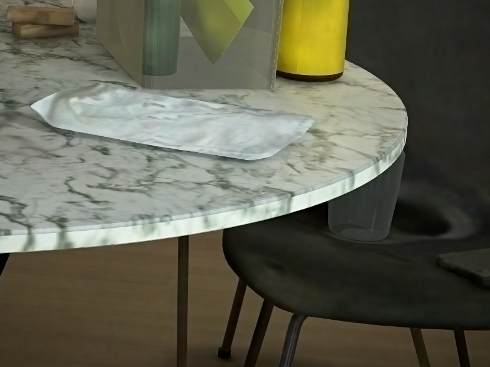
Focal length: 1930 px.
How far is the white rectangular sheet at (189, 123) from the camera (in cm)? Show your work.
Actual span ~ 24.6 cm
Edge pixels: (39, 100), (294, 140)
Span in the image = sqrt((294 - 39)**2 + (140 - 100)**2) = 258 px
Distance = focal length * actual span / span in the image = 1930 * 24.6 / 258 = 184.0 cm
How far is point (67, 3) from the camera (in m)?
2.410
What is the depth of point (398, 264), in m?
2.381
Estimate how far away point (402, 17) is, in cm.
262.7
